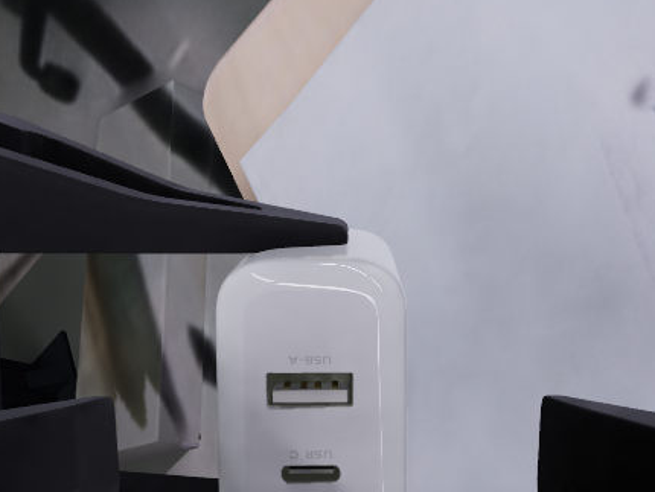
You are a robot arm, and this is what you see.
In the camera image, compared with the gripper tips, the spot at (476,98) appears higher.
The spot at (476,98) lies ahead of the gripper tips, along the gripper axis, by 22.6 centimetres.
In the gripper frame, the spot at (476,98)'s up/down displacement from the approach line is 1.8 centimetres up.
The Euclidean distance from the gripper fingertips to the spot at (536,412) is 17.5 centimetres.
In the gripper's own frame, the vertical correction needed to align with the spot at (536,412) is 6.9 centimetres down.
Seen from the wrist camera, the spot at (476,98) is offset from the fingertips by 4.7 centimetres right.
